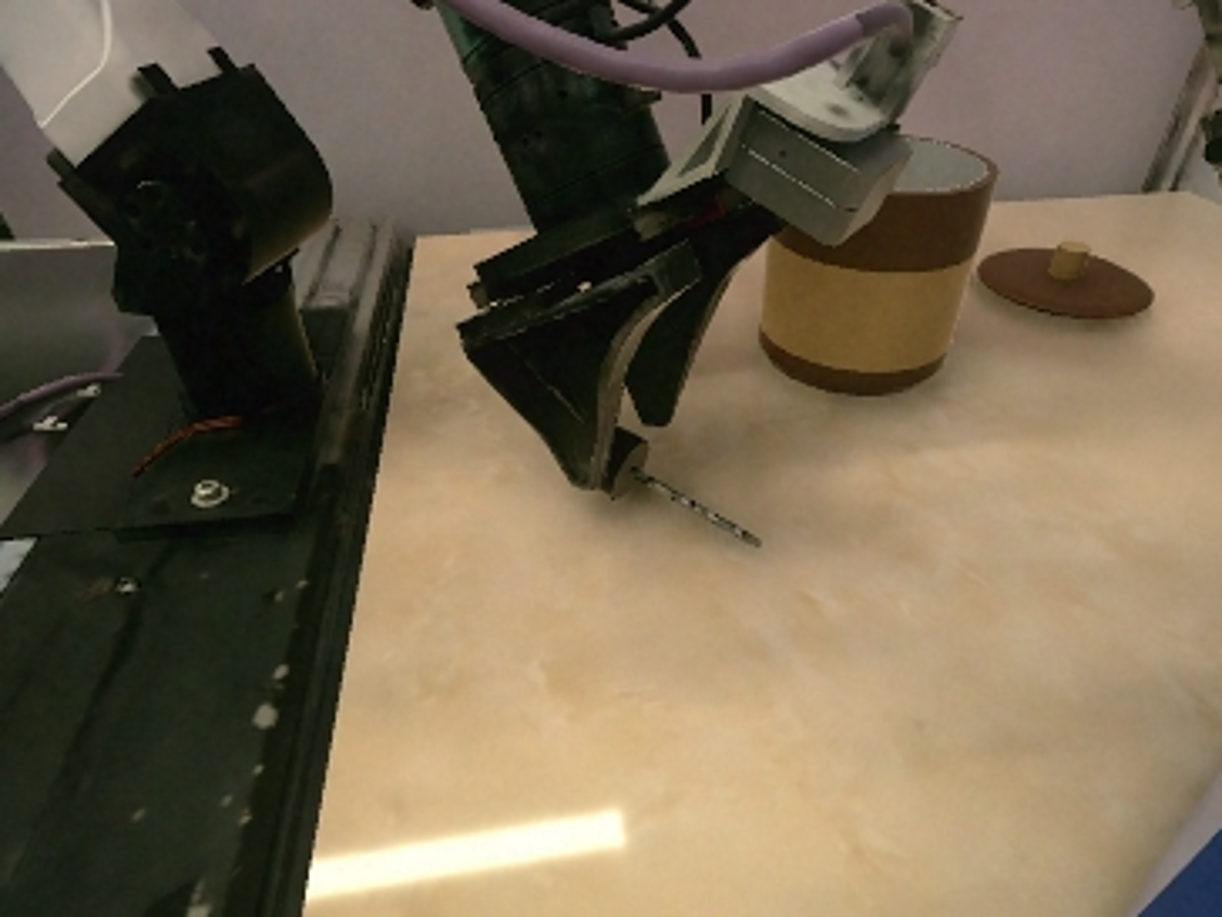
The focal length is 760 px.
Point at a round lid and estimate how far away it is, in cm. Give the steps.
Location: (1055, 273)
Endpoints: (981, 280), (1143, 280)
Apparent span = 1143 - 981 = 162 px
Physical span ≈ 11.1 cm
Depth = focal length · physical span / apparent span = 760 · 11.1 / 162 = 52.1 cm
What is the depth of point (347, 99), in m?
0.592
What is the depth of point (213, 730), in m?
0.255
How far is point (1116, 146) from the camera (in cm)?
72.3
